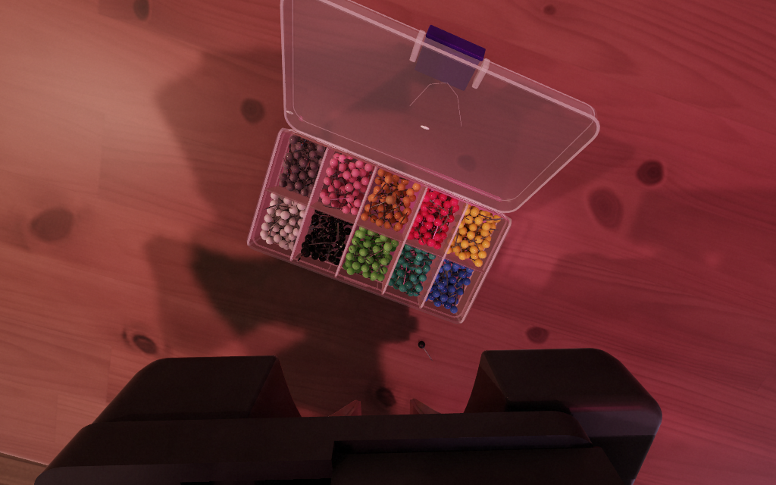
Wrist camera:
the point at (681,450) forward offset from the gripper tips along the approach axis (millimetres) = 39
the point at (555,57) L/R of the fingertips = right
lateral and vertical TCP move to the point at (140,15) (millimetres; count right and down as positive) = -120, -165
